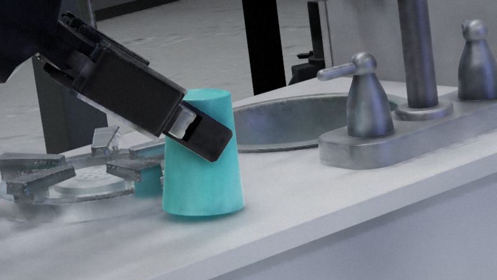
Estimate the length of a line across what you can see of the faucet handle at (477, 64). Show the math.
Real span ≈ 5.3 cm
Opposite edges: (477, 19), (477, 100)
Span in pixels = 100 − 19 = 81 px
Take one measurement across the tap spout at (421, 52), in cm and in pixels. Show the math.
Real span ≈ 1.9 cm
Opposite edges: (403, 54), (433, 51)
Span in pixels = √((433 − 403)² + (54 − 51)²) = 30 px
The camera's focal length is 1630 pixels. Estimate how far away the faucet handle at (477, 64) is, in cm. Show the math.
Distance = focal length × real span / span in pixels = 1630 × 5.3 / 81 = 106.7 cm
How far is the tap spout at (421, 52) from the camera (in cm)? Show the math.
Distance = focal length × real span / span in pixels = 1630 × 1.9 / 30 = 103.2 cm
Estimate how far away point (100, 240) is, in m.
0.932
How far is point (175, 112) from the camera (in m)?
0.903
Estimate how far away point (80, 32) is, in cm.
90.3
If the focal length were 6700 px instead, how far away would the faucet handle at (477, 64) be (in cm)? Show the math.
Distance = focal length × real span / span in pixels = 6700 × 5.3 / 81 = 438.4 cm
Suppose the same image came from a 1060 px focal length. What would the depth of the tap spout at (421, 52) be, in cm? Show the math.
Distance = focal length × real span / span in pixels = 1060 × 1.9 / 30 = 67.1 cm
